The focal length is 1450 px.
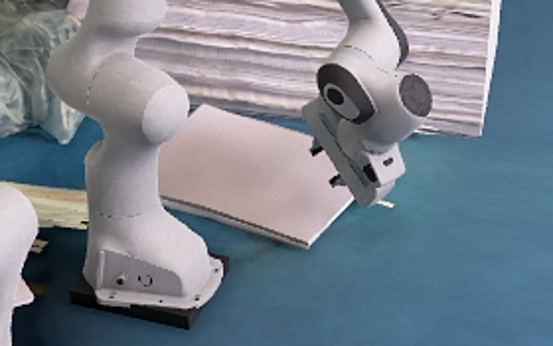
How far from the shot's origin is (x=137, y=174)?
2210mm

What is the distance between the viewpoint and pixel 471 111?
2.742 metres

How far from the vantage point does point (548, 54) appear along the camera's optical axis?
307.3cm

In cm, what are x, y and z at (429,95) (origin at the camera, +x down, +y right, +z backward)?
(-12.0, 23.8, -225.2)

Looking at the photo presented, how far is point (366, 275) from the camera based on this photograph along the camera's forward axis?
7.848ft

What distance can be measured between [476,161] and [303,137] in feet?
1.075

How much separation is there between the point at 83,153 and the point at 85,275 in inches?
17.17

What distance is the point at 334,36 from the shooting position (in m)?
2.723

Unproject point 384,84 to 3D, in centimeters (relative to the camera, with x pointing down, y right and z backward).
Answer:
(-13.7, 16.6, -223.1)

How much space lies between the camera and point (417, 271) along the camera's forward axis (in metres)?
2.401

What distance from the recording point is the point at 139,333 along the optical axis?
2265 millimetres

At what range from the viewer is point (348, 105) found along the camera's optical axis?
2253 mm

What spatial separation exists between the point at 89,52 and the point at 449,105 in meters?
0.851

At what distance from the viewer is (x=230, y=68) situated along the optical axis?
110.61 inches

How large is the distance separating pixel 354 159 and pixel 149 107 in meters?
0.404

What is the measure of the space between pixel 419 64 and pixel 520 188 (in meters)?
0.307

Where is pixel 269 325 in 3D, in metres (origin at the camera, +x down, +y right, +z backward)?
(0.237, -0.010, -2.281)
